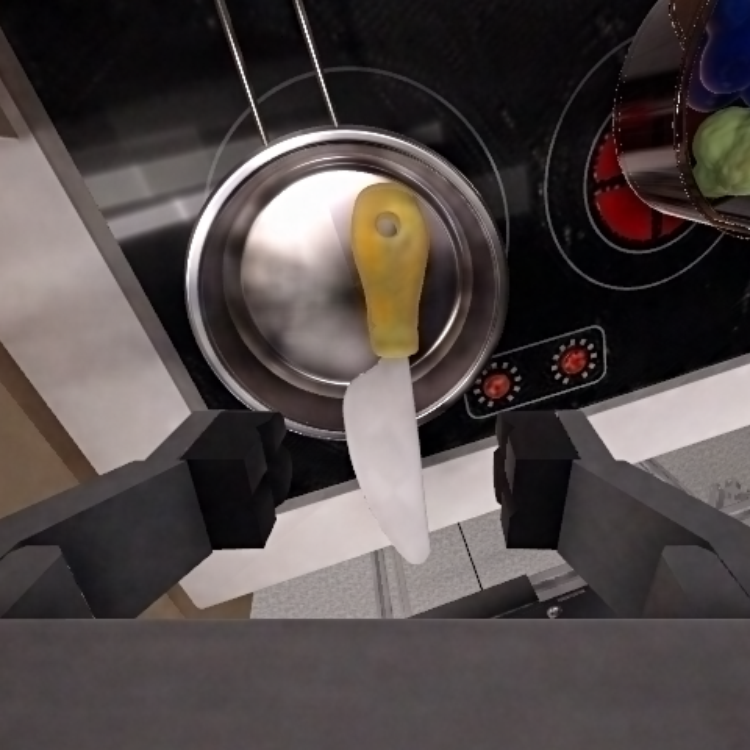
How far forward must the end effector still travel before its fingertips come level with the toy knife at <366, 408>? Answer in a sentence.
Moving straight along its axis, the tool tip reaches the level of the toy knife after 60 mm.

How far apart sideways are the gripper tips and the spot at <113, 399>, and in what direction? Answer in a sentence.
Measured sideways from the fingers, the position of the spot at <113, 399> is 111 mm left.

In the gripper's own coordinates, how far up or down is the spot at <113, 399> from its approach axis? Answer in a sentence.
For the arm to point straight at the spot at <113, 399>, its up/down shift in the gripper's frame is 30 mm down.

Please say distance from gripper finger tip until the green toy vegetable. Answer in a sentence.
The Euclidean distance from the gripper fingertips to the green toy vegetable is 147 mm.

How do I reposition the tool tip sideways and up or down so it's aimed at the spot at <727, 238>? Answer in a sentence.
Centering the claw on the spot at <727, 238> means moving it 134 mm right and 21 mm up.

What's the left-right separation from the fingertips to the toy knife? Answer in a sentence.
The left/right gap between the gripper fingers and the toy knife measures 14 mm left.

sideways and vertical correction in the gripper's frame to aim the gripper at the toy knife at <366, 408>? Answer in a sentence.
In the gripper frame, pointing the fingers straight at the toy knife at <366, 408> calls for a shift of 14 mm left and 27 mm down.

